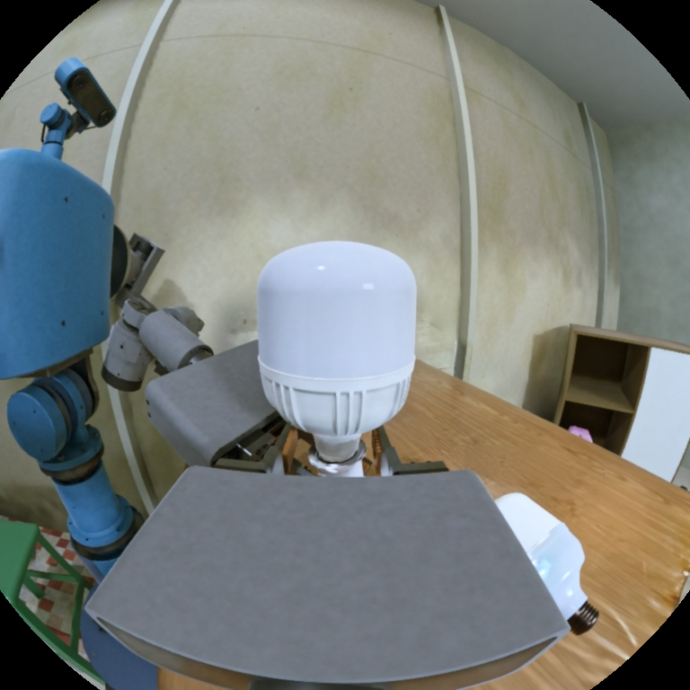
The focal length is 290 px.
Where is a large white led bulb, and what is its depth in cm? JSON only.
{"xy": [349, 373], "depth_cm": 13.5}
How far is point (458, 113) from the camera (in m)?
0.877
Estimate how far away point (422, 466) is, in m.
0.124
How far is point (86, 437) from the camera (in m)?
0.292
